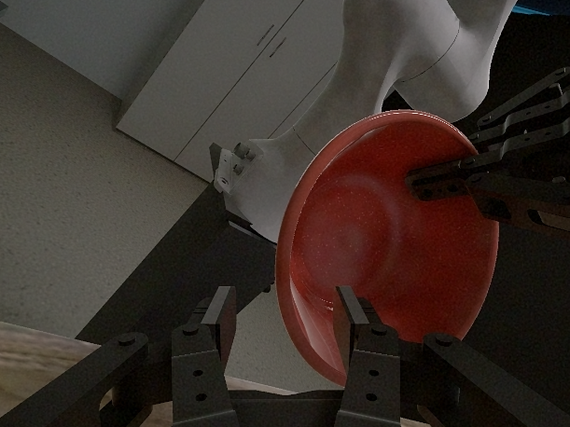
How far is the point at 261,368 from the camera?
1.69 meters

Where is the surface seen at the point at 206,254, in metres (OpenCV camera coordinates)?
(-0.117, 0.062, 0.542)

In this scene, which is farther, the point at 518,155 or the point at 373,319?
the point at 518,155

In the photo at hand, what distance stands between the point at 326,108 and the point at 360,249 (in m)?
0.29

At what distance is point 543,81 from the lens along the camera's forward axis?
0.23 m

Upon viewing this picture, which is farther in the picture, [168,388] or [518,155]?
[518,155]

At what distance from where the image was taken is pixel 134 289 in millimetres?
666

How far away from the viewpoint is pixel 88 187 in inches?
67.29

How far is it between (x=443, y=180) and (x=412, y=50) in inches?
11.28

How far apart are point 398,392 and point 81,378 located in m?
0.08

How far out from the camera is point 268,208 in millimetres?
537

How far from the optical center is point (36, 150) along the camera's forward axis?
1.64 meters

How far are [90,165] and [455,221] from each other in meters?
1.94

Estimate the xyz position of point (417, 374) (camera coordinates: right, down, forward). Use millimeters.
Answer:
(40, 48, 110)

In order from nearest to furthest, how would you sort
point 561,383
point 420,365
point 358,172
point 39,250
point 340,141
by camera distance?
point 420,365
point 340,141
point 358,172
point 39,250
point 561,383

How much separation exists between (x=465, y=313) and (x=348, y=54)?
0.35 m

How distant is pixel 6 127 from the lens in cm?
160.4

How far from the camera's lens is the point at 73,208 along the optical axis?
61.14 inches

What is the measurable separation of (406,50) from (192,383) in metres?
0.46

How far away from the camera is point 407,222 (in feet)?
0.90

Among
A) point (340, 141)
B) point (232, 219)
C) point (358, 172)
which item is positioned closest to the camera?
point (340, 141)

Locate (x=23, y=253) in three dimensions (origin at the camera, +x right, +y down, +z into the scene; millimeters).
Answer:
(-897, 136, 1248)
